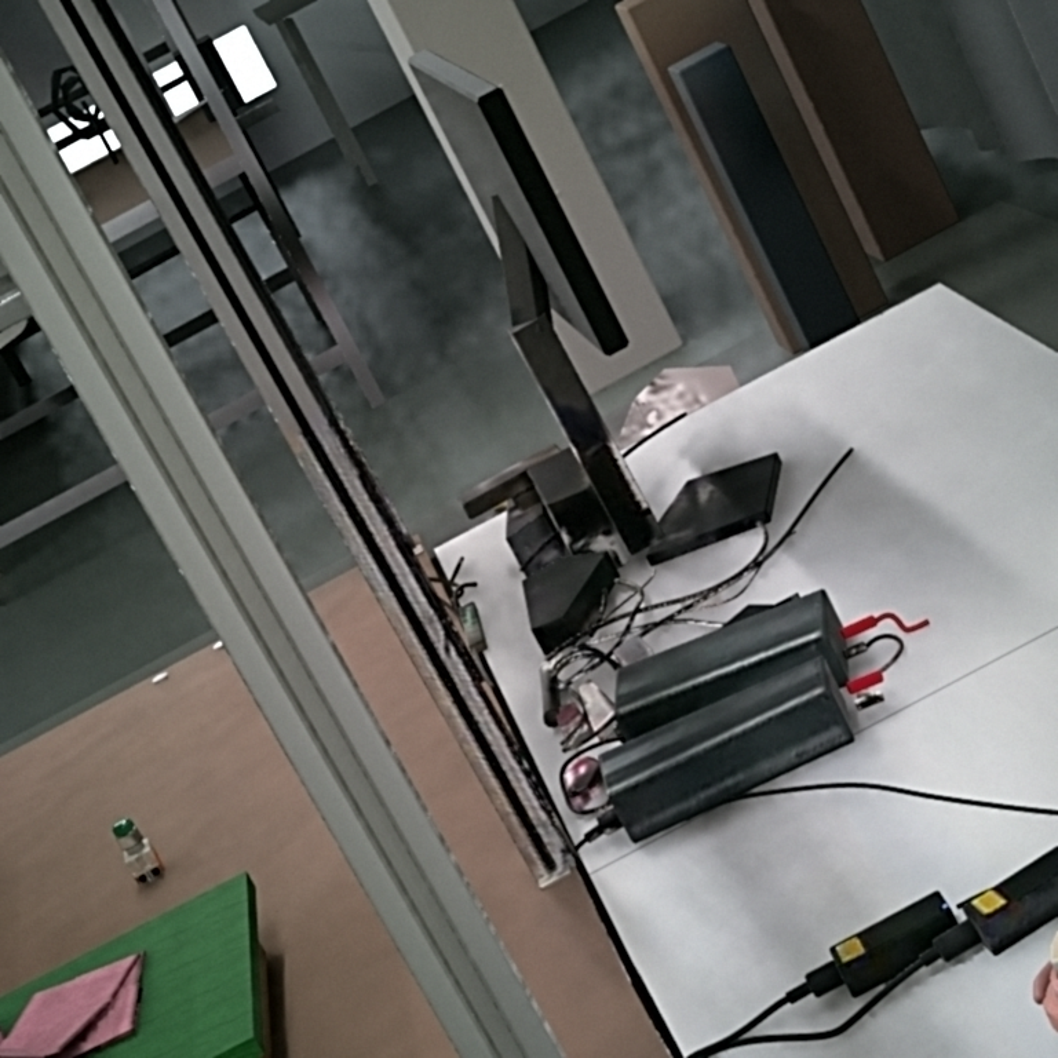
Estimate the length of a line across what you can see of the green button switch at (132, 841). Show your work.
True size ~ 7.4 cm
Opposite edges: (121, 819), (151, 878)
Size in the image = sqrt((151 - 121)**2 + (878 - 819)**2) = 66 px
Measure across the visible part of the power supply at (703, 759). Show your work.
True size ~ 23.4 cm
Opposite edges: (610, 802), (843, 695)
Size in the image = sqrt((843 - 610)**2 + (802 - 695)**2) = 256 px
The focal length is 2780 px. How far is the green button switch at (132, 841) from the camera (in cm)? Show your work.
Distance = focal length * true size / size in the image = 2780 * 7.4 / 66 = 311.7 cm
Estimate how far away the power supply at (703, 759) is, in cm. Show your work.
Distance = focal length * true size / size in the image = 2780 * 23.4 / 256 = 254.1 cm
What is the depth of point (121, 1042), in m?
2.501
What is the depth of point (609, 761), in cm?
260.7
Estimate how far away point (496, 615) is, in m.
3.297
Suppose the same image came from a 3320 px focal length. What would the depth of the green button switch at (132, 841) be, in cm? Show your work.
Distance = focal length * true size / size in the image = 3320 * 7.4 / 66 = 372.2 cm
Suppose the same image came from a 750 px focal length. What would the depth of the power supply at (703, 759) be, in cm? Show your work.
Distance = focal length * true size / size in the image = 750 * 23.4 / 256 = 68.6 cm
